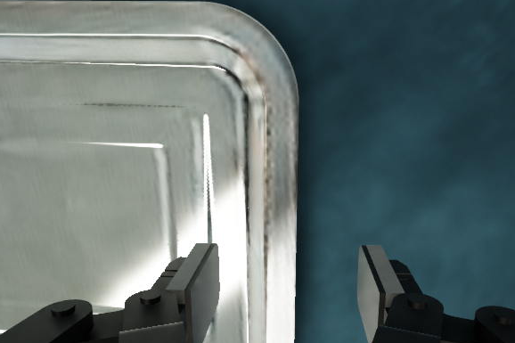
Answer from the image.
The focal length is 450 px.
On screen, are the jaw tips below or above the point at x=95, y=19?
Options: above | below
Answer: below
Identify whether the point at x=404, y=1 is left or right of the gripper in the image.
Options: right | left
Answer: right
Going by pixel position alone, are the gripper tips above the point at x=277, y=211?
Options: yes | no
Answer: no
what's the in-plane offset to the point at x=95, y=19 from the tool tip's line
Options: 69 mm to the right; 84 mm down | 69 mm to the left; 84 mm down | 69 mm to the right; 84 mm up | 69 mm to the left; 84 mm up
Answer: 69 mm to the left; 84 mm up
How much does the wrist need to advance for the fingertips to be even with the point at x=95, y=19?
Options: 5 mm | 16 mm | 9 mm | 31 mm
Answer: 31 mm
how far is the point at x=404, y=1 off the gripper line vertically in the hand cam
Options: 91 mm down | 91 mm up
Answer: 91 mm up
